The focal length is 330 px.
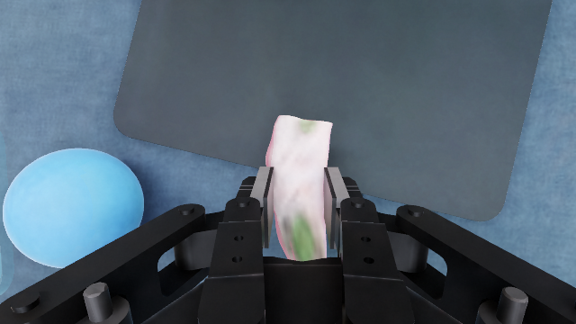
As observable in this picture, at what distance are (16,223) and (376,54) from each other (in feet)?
0.683

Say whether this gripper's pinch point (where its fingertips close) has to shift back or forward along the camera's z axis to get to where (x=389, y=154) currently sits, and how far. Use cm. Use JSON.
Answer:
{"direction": "forward", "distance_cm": 4.8}

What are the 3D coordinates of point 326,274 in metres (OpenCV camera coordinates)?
(0.009, 0.028, 0.081)

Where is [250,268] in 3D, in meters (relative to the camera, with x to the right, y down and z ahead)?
(-0.008, 0.024, 0.074)

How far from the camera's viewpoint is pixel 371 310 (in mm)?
59

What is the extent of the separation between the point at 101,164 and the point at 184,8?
110 mm

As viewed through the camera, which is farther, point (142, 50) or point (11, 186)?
point (142, 50)

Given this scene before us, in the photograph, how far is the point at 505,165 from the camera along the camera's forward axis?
0.201m

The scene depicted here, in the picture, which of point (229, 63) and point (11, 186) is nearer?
point (11, 186)

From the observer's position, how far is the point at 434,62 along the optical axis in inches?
8.02

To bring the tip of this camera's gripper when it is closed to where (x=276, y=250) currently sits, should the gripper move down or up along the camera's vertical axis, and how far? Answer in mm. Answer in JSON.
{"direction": "down", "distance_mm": 41}

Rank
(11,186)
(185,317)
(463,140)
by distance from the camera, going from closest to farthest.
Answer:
(185,317)
(11,186)
(463,140)

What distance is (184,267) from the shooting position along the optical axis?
0.363 feet

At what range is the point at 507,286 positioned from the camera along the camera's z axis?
0.253 ft

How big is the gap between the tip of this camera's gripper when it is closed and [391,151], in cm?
7.9

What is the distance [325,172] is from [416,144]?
3.34 inches

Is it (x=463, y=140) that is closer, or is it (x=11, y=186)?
(x=11, y=186)

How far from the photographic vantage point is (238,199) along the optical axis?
0.116 meters

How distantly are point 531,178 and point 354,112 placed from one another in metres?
0.117

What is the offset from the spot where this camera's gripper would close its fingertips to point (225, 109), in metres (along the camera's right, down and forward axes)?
(-0.044, -0.047, 0.051)

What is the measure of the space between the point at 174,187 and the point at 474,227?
18.8cm

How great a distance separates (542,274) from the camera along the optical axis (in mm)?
80

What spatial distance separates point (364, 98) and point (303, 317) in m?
0.160

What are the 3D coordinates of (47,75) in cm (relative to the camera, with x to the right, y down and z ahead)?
(-15.4, -5.6, 21.1)

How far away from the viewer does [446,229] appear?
9.9 cm

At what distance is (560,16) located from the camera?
0.674ft

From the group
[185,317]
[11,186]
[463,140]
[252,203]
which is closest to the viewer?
[185,317]
